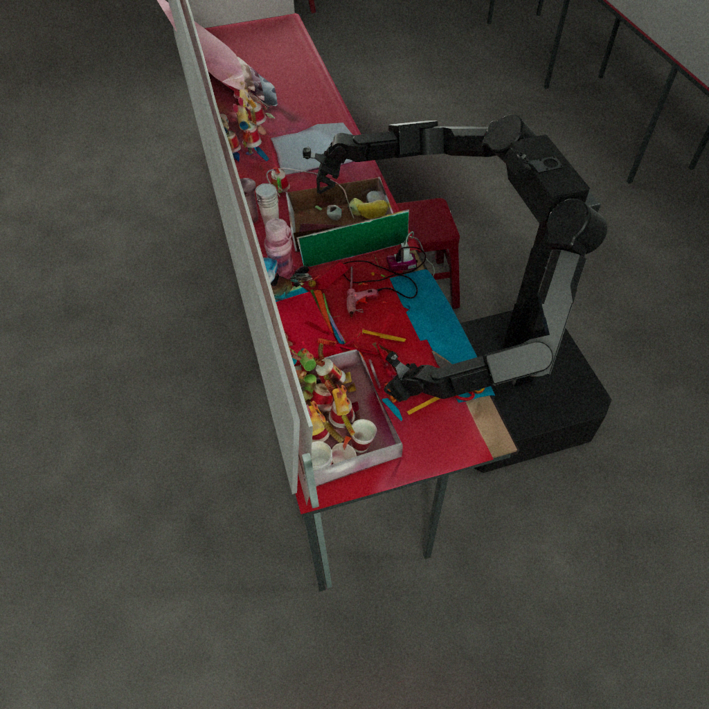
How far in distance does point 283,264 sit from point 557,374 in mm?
1214

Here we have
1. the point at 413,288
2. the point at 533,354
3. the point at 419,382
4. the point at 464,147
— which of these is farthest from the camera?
the point at 413,288

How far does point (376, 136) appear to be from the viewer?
2083 mm

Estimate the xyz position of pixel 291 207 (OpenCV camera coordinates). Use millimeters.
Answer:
(-240, -558, 2400)

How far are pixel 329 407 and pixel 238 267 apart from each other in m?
0.61

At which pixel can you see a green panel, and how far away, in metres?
[360, 244], 2.272 metres

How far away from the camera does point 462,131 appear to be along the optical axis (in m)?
2.01

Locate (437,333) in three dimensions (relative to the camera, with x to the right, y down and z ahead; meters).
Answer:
(0.276, -0.070, 2.091)

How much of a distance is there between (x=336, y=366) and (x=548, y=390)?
106.1 cm

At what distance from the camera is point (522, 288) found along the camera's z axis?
7.455 feet

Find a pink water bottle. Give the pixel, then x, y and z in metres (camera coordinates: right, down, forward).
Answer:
(283, 248), at (-0.238, -0.356, 2.122)

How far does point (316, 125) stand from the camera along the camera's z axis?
2.80 meters

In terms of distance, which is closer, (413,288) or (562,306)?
(562,306)

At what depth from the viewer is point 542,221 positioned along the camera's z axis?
1.76 meters

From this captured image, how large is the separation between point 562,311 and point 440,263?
5.559ft

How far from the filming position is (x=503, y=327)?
8.988ft

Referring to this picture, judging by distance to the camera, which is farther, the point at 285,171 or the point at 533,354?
the point at 285,171

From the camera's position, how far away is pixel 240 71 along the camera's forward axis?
2.87m

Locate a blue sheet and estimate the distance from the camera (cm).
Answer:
[442,319], 212.6 cm

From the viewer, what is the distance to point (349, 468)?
1762 mm
